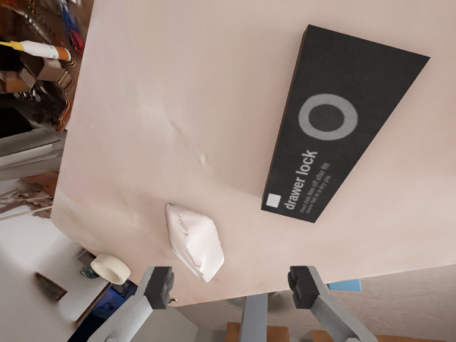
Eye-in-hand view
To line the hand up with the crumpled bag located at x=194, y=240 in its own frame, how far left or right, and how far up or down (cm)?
left 4.0; down 4.4
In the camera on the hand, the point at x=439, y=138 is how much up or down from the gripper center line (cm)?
up 7.6
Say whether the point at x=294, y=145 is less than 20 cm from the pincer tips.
yes
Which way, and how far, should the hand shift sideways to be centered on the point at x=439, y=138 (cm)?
right 15.4
